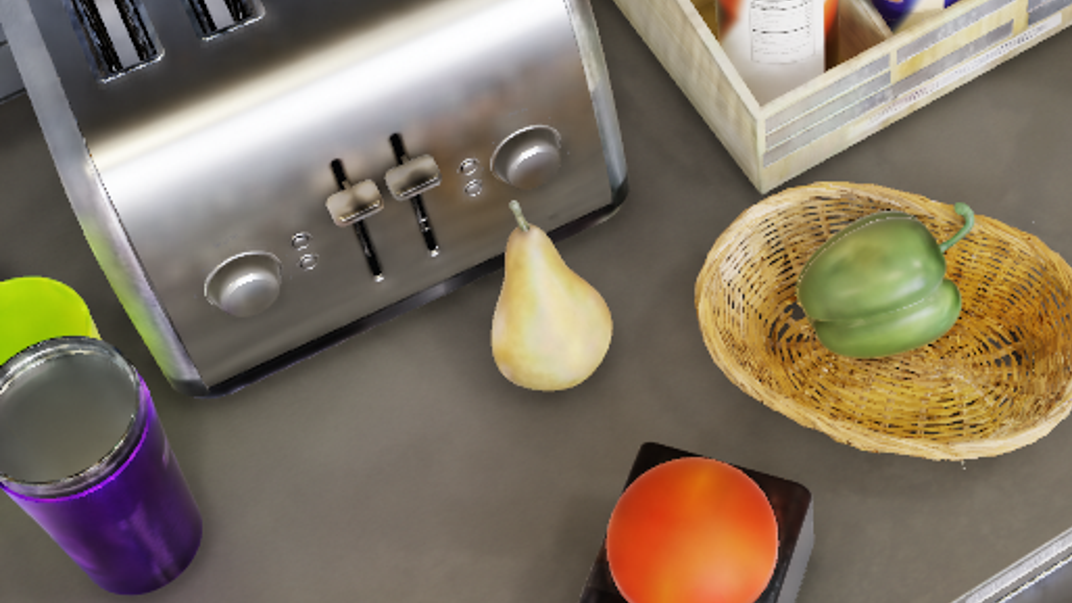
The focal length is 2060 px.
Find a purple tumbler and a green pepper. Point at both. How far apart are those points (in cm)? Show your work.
Purple tumbler: pixel (86, 405), depth ≈ 108.6 cm
Green pepper: pixel (845, 299), depth ≈ 114.0 cm
Gap in the image plane ≈ 40.4 cm
Depth gap = 114.0 − 108.6 = 5.4 cm
Total distance = √(gap in the image plane² + depth gap²) = √(40.4² + 5.4²) = 40.8 cm
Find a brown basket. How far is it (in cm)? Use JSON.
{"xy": [1010, 422], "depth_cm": 115.7}
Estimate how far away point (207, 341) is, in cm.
114.5
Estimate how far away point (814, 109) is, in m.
1.234
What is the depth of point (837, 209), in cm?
126.6
